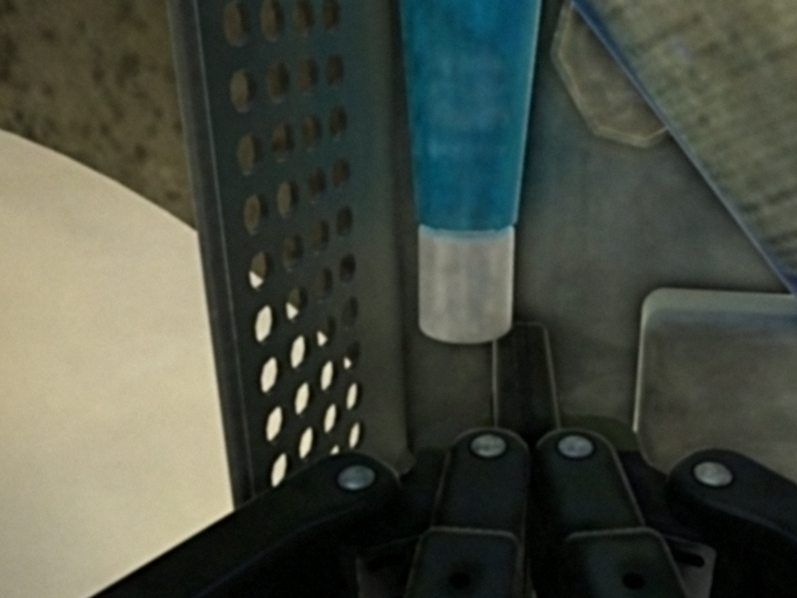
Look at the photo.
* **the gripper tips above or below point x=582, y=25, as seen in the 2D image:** below
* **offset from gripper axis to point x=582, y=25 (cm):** right by 1 / up by 6
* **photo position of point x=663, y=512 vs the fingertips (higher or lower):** lower
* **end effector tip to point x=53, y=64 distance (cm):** 11
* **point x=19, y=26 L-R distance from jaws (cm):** left by 10
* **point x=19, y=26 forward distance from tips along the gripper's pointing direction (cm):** 3
